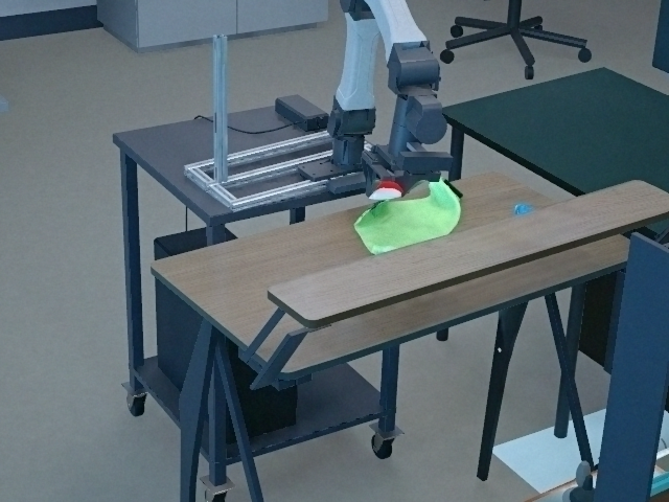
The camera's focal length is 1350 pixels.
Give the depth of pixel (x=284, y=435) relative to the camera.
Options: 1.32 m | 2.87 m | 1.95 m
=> 2.87 m
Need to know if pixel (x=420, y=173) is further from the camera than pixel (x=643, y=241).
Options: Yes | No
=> Yes
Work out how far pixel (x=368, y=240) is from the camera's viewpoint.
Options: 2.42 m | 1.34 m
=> 2.42 m
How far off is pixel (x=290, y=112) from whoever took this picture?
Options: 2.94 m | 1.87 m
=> 2.94 m
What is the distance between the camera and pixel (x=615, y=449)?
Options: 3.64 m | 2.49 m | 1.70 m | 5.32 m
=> 1.70 m
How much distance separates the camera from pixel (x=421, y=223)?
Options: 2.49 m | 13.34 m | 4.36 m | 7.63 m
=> 2.49 m
